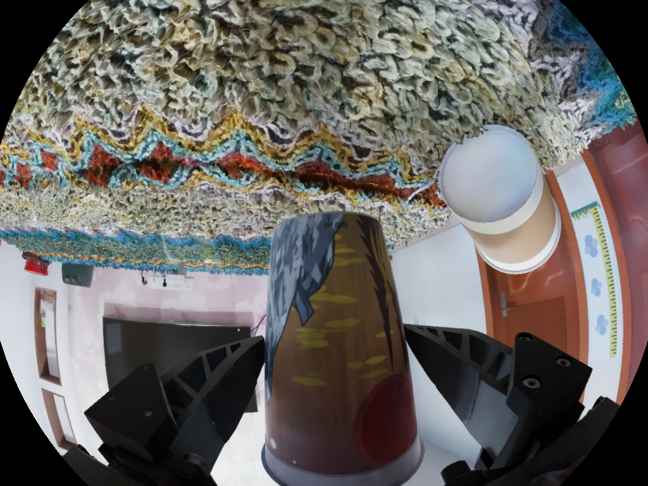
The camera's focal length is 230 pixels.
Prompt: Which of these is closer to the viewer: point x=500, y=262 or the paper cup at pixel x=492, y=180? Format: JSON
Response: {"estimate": "paper cup at pixel x=492, y=180"}

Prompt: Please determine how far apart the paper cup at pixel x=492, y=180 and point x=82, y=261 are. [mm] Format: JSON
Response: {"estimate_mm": 597}

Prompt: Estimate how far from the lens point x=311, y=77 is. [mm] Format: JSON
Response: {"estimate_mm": 71}

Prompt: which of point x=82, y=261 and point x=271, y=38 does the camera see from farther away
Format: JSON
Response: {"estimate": "point x=82, y=261"}

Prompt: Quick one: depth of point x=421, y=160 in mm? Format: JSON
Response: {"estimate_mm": 123}

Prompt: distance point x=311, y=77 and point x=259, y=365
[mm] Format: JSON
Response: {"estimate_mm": 125}

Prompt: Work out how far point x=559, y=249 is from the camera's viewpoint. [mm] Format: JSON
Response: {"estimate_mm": 1094}

